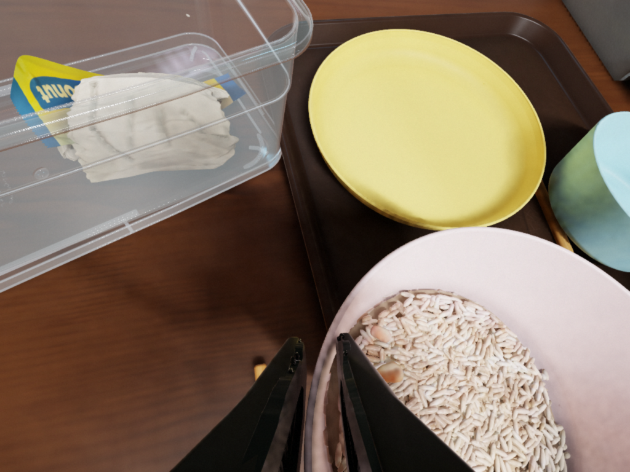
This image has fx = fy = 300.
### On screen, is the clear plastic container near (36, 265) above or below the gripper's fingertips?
Above

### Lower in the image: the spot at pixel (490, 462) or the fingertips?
The spot at pixel (490, 462)

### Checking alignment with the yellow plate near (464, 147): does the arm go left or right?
Right

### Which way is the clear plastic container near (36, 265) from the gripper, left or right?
Left

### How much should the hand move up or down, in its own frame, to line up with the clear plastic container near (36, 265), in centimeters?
1.8 cm down

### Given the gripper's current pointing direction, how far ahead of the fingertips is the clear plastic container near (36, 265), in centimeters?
7.9 cm

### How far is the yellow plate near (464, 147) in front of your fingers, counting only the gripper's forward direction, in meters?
0.189 m

